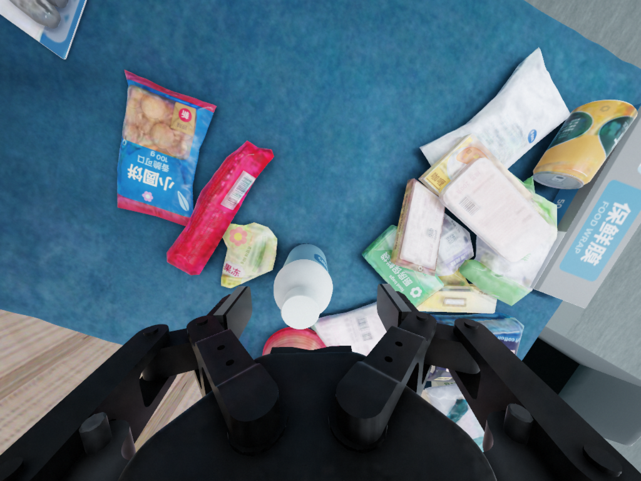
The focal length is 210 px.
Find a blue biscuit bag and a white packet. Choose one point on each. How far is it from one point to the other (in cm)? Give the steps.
Blue biscuit bag: at (151, 170), depth: about 29.9 cm
White packet: at (520, 96), depth: about 27.9 cm
Offset in the image plane: about 51.3 cm
Depth offset = 29.9 - 27.9 = 2.0 cm
Distance = sqrt(offset in the image plane^2 + depth offset^2) = sqrt(51.3^2 + 2.0^2) = 51.3 cm
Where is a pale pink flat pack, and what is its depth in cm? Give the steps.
Position in the image: (493, 214)
Edges: (457, 173), (533, 249)
Apparent span = sqrt((533 - 457)^2 + (249 - 173)^2) = 107 px
True span: about 14.7 cm
Depth = focal length * true span / apparent span = 210 * 14.7 / 107 = 28.9 cm
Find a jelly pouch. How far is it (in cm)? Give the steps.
Position in the image: (256, 238)
Edges: (248, 280), (250, 223)
Apparent span = sqrt((250 - 248)^2 + (280 - 223)^2) = 57 px
True span: about 9.4 cm
Depth = focal length * true span / apparent span = 210 * 9.4 / 57 = 34.6 cm
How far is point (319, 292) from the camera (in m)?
0.218
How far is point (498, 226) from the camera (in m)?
0.280
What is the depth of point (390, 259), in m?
0.331
